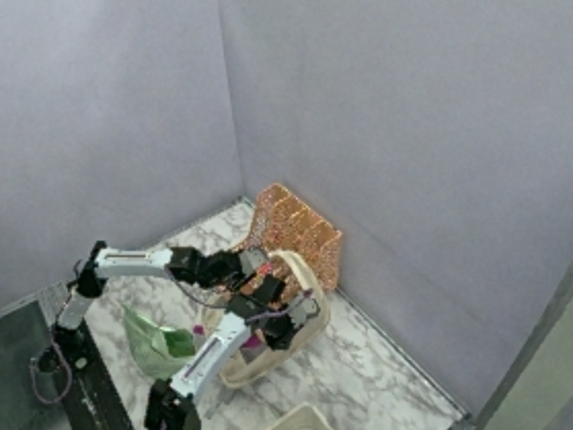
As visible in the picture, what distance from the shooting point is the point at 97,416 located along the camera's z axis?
1.283 m

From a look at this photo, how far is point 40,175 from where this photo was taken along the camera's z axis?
134.4cm

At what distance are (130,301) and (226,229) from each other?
0.436 m

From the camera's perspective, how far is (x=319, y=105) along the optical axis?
1.156 metres

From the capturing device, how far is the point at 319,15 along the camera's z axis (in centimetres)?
98.8

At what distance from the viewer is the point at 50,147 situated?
131.3 centimetres

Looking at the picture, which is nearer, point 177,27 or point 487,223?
point 487,223

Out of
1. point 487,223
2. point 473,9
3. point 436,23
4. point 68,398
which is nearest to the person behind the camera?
point 473,9

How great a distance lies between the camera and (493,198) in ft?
2.757

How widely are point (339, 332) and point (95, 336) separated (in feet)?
2.550

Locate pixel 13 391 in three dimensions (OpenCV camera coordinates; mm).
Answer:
(-768, 487, 1336)

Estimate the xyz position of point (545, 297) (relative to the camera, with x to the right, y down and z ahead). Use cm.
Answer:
(52.8, 16.0, 85.9)

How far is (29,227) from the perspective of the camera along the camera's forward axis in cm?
142.0

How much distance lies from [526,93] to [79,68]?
3.836 ft

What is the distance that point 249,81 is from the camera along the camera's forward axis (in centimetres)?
140.6

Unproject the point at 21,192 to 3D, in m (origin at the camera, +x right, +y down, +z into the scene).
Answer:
(-0.792, -0.081, 1.341)

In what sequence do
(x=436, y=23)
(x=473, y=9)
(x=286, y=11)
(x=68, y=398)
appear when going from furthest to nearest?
(x=68, y=398) → (x=286, y=11) → (x=436, y=23) → (x=473, y=9)

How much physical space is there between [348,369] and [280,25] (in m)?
1.025

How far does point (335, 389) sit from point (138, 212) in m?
0.920

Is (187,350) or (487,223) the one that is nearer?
(487,223)

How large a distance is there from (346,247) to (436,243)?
1.321 feet

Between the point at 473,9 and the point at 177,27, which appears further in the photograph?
the point at 177,27

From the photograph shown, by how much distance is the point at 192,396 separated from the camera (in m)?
0.841
